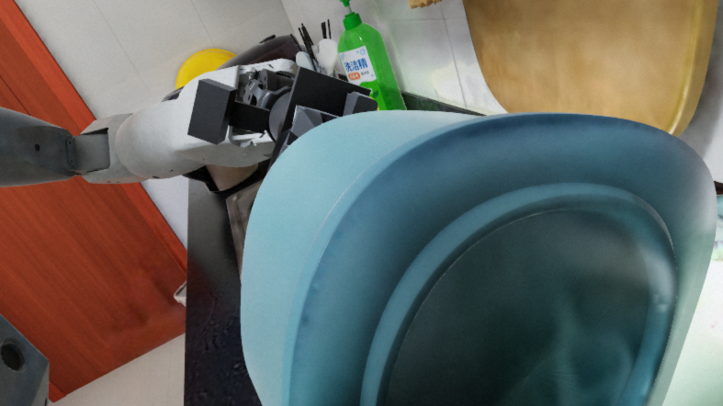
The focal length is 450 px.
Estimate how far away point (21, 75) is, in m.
1.571
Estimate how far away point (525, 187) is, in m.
0.100
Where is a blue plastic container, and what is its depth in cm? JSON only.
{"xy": [551, 225], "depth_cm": 10.6}
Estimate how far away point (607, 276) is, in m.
0.117
